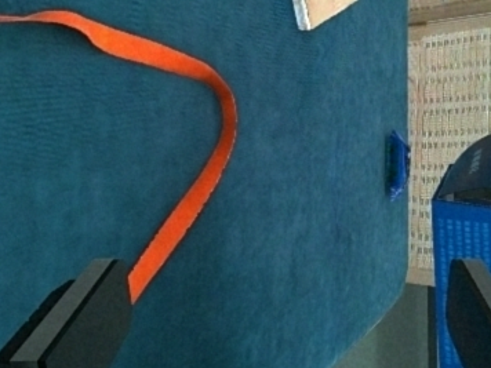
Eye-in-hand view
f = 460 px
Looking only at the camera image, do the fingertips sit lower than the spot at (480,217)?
Yes
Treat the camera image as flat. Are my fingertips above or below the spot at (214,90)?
Below
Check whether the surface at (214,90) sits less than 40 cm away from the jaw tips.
Yes
